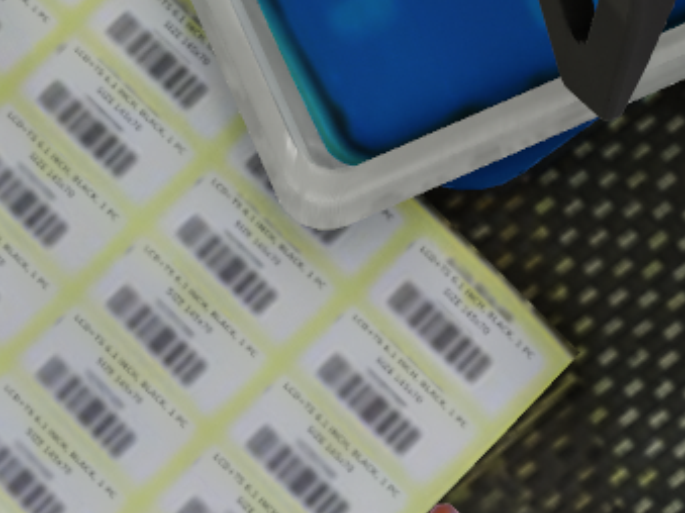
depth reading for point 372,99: 81.8cm
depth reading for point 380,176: 80.5cm
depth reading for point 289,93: 82.2cm
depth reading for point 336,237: 81.5cm
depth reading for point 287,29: 82.4cm
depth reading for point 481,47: 81.9cm
